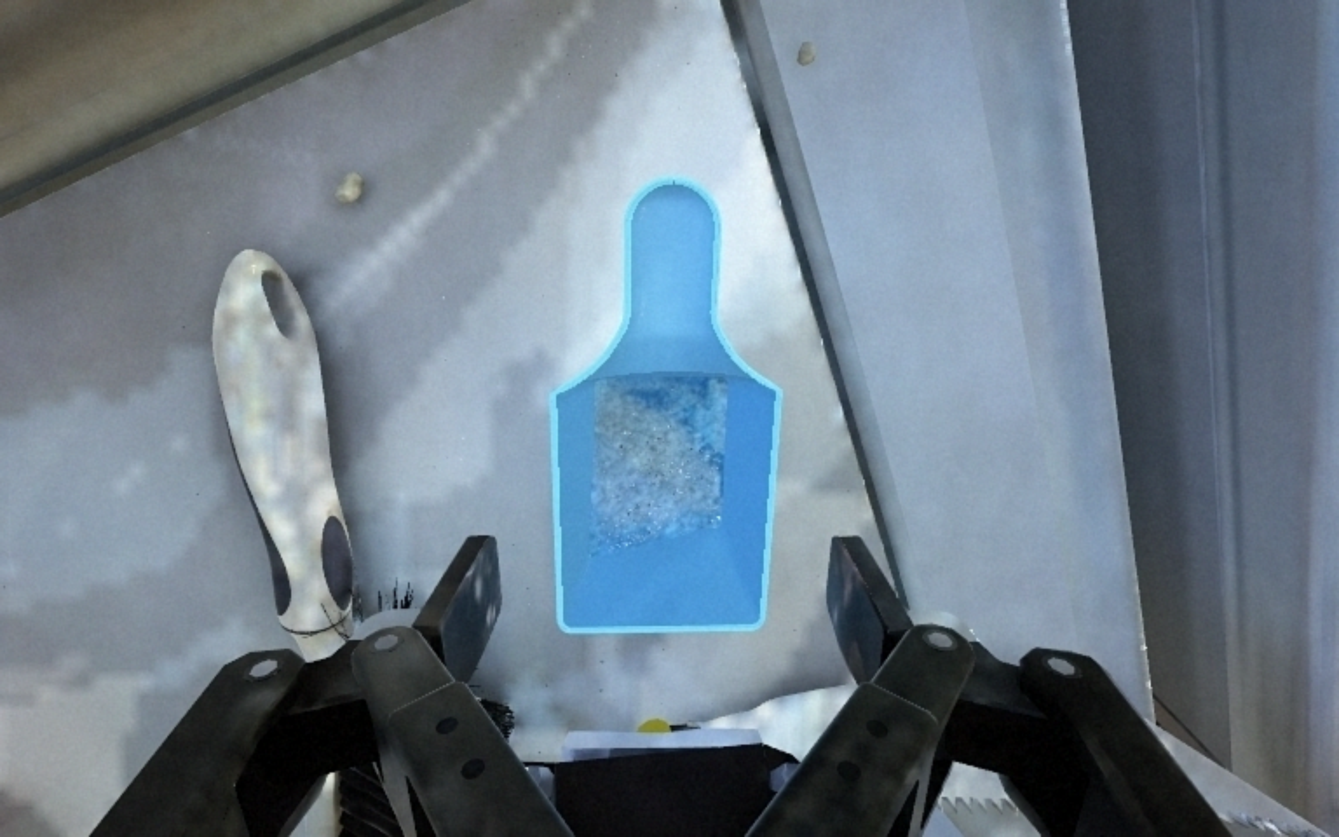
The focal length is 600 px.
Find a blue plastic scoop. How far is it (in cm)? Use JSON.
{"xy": [682, 539], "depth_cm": 21.0}
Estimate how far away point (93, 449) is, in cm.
20.6
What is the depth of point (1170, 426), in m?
0.281
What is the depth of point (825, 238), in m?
0.187
